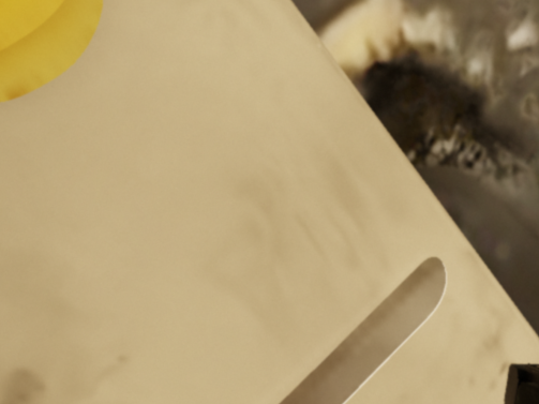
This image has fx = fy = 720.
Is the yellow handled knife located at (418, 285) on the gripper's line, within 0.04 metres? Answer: no
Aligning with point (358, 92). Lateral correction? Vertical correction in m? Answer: right by 0.049 and up by 0.004
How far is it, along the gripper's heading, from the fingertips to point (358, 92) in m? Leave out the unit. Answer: 0.126
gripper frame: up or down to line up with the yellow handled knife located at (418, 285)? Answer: down
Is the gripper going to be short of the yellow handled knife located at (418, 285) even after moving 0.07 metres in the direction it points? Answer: yes
